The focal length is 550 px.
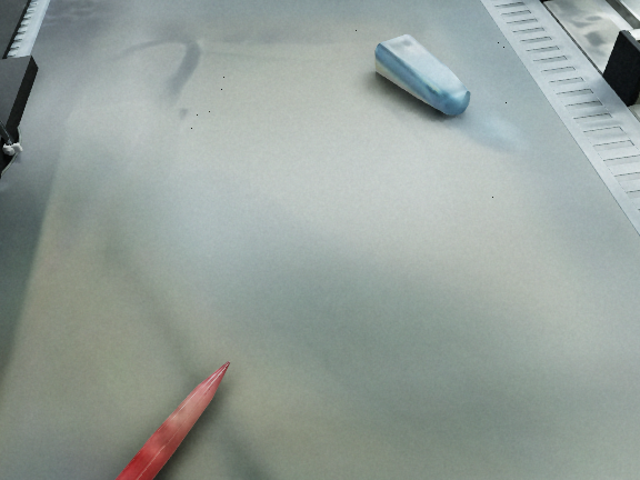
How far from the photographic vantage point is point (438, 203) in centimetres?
28.0

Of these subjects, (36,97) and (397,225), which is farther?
(36,97)

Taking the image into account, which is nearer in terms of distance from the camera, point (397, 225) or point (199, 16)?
point (397, 225)

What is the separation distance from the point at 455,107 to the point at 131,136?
19.3 cm

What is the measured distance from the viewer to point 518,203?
10.90 inches

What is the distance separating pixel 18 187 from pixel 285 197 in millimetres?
157

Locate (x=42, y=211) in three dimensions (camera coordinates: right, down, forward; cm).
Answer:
(-15.3, -1.6, 29.4)

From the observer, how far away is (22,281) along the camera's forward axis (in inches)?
10.36

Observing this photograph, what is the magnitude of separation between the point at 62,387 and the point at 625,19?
417mm

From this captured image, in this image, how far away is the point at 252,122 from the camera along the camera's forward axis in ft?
1.09

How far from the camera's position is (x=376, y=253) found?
0.26 metres

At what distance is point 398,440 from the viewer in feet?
0.68

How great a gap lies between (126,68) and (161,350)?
23.3cm

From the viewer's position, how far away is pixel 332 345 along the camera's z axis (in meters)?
0.23

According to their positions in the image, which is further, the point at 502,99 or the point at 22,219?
the point at 502,99

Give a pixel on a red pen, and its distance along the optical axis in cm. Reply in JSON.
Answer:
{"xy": [178, 421], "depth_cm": 20.3}

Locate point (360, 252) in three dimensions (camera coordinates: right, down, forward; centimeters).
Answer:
(1.9, 0.6, 26.3)

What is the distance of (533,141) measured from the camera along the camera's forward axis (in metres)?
0.30

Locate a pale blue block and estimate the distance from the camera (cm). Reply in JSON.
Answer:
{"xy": [441, 85], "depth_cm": 31.7}
